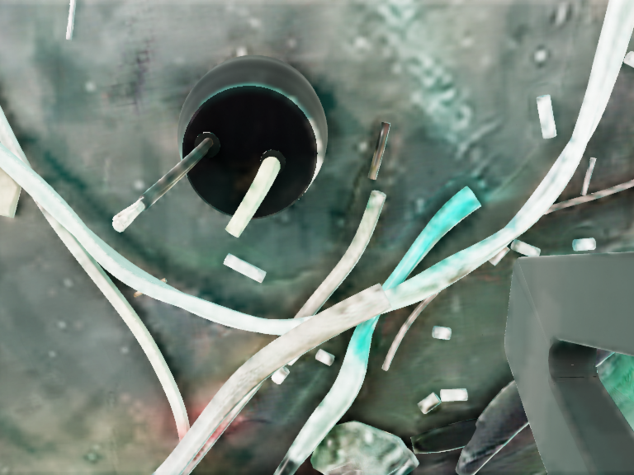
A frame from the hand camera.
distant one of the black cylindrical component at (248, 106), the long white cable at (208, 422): the long white cable
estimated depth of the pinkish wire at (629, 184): 21 centimetres
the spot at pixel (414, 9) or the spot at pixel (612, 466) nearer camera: the spot at pixel (612, 466)
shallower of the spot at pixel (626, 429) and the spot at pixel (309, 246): the spot at pixel (626, 429)
